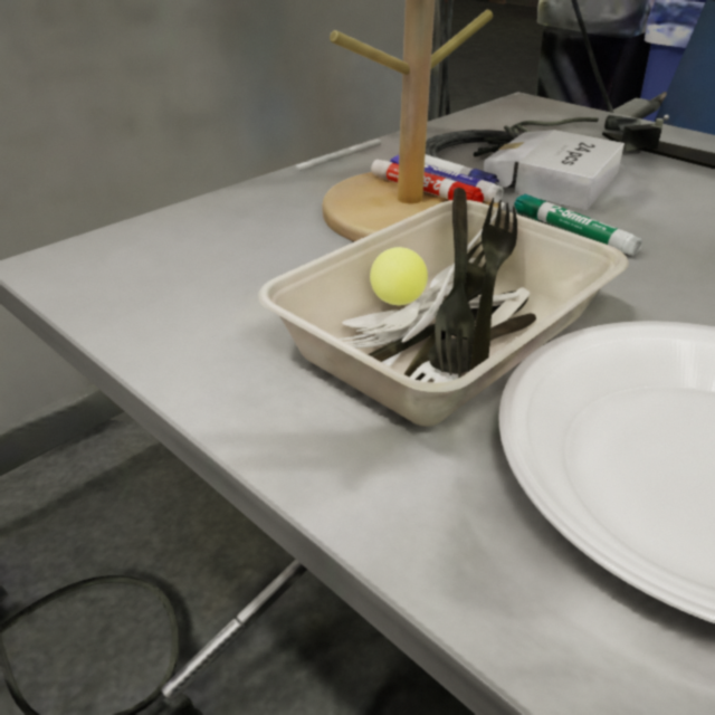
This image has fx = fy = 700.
1. Would the white cardboard box at [581, 159] be more than 100 centimetres from the camera in this shot? (yes/no)
No
2. Find the distance between the yellow ball at [406, 269] and the camera.
46.6 centimetres
3. Which is closer: the point at [423, 318], the point at [205, 39]?
The point at [423, 318]
4. Please give distance of the point at [25, 3] from the point at [179, 86].
28.1 centimetres
5. I need the actual distance from the white cardboard box at [581, 159] to the point at [156, 589], not the on-screen one.
93.3 centimetres
6. From where the camera is, is the black plastic fork at [496, 238] the more distant one compared to the point at [353, 69]? (yes/no)
No
